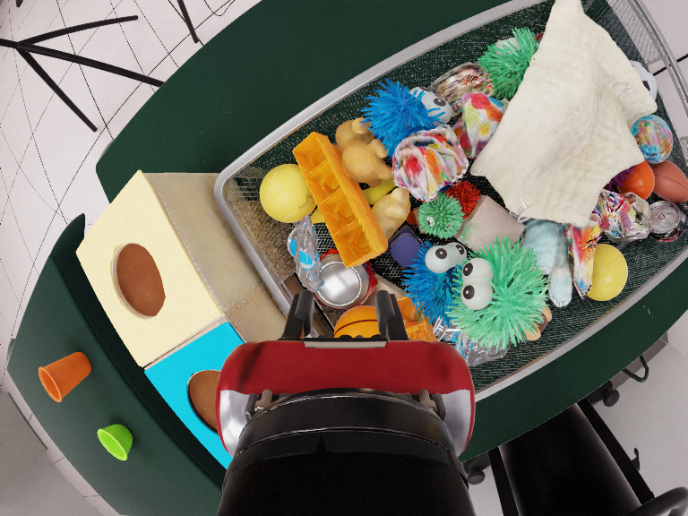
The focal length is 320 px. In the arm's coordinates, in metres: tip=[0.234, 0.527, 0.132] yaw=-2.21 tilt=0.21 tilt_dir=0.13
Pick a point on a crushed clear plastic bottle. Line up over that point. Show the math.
Crushed clear plastic bottle: at (304, 259)
Going straight down, the gripper lands at: (358, 265)
Error right in the image ≈ -0.042 m
Error up in the image ≈ 0.013 m
Image right, in the arm's axes = (cos(yaw), sin(yaw)) = (cos(-2.21), sin(-2.21)) = (-0.597, -0.803)
Image up, in the arm's axes = (-sin(yaw), cos(yaw)) = (0.803, -0.597)
Move = error right · image right + error up · image up = -0.042 · (-0.597, -0.803) + 0.013 · (0.803, -0.597) = (0.036, 0.026) m
New position = tip + move = (0.234, 0.527) + (0.036, 0.026) = (0.270, 0.553) m
Distance to move = √(0.036² + 0.026²) = 0.044 m
Lined up already (within 0.02 m)? 0.044 ≥ 0.02, so no
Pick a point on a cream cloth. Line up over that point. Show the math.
Cream cloth: at (564, 96)
Going straight down, the gripper lands at: (358, 265)
Error right in the image ≈ 0.173 m
Error up in the image ≈ 0.161 m
Image right, in the arm's axes = (cos(yaw), sin(yaw)) = (cos(-2.21), sin(-2.21)) = (-0.597, -0.803)
Image up, in the arm's axes = (-sin(yaw), cos(yaw)) = (0.803, -0.597)
Move = error right · image right + error up · image up = 0.173 · (-0.597, -0.803) + 0.161 · (0.803, -0.597) = (0.026, -0.235) m
New position = tip + move = (0.234, 0.527) + (0.026, -0.235) = (0.260, 0.292) m
Distance to move = √(0.026² + (-0.235)²) = 0.236 m
Lined up already (within 0.02 m)? 0.236 ≥ 0.02, so no
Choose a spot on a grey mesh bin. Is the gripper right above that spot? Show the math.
Grey mesh bin: at (381, 68)
Going straight down, the gripper lands at: (358, 265)
Error right in the image ≈ 0.021 m
Error up in the image ≈ 0.176 m
Image right, in the arm's axes = (cos(yaw), sin(yaw)) = (cos(-2.21), sin(-2.21)) = (-0.597, -0.803)
Image up, in the arm's axes = (-sin(yaw), cos(yaw)) = (0.803, -0.597)
Move = error right · image right + error up · image up = 0.021 · (-0.597, -0.803) + 0.176 · (0.803, -0.597) = (0.129, -0.122) m
New position = tip + move = (0.234, 0.527) + (0.129, -0.122) = (0.363, 0.405) m
Distance to move = √(0.129² + (-0.122)²) = 0.178 m
Lined up (within 0.02 m)? 0.178 ≥ 0.02, so no
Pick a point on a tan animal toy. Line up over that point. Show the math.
Tan animal toy: at (368, 164)
Going straight down, the gripper lands at: (358, 265)
Error right in the image ≈ 0.008 m
Error up in the image ≈ 0.095 m
Image right, in the arm's axes = (cos(yaw), sin(yaw)) = (cos(-2.21), sin(-2.21)) = (-0.597, -0.803)
Image up, in the arm's axes = (-sin(yaw), cos(yaw)) = (0.803, -0.597)
Move = error right · image right + error up · image up = 0.008 · (-0.597, -0.803) + 0.095 · (0.803, -0.597) = (0.072, -0.063) m
New position = tip + move = (0.234, 0.527) + (0.072, -0.063) = (0.306, 0.464) m
Distance to move = √(0.072² + (-0.063)²) = 0.096 m
Lined up already (within 0.02 m)? 0.096 ≥ 0.02, so no
